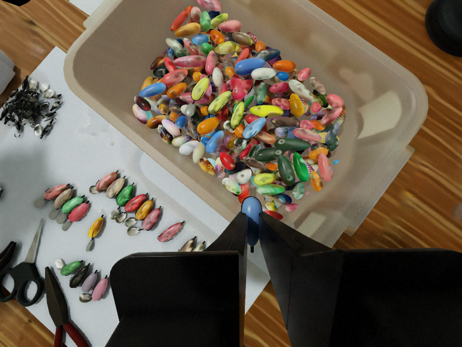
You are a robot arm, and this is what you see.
hand lateral shift for the red handled needle nose pliers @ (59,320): 24.4 cm to the left
forward gripper travel left to the red handled needle nose pliers: 6.5 cm
Camera frame vertical offset sign from the gripper's centerline for the red handled needle nose pliers: Down
